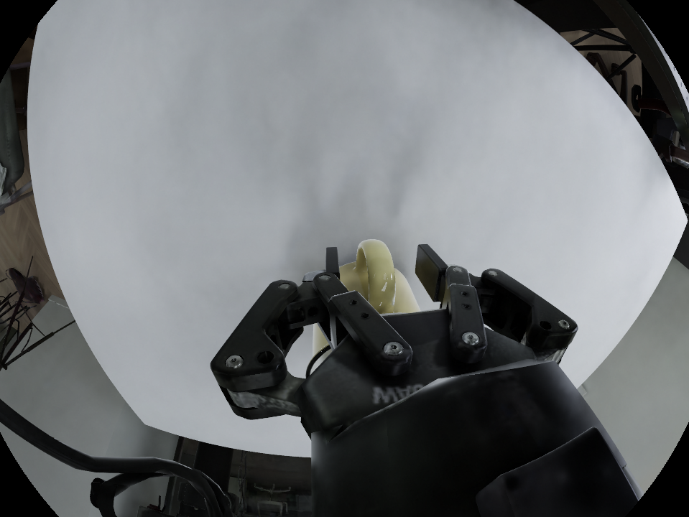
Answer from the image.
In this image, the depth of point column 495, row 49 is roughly 13.2 centimeters.
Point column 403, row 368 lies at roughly 6.9 centimeters from the camera.
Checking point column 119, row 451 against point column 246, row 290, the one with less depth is point column 246, row 290.
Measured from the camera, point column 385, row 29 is 12.8 centimeters away.
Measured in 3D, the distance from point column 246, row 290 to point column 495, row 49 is 29.1 centimeters.
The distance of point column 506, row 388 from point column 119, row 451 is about 152.6 centimeters.
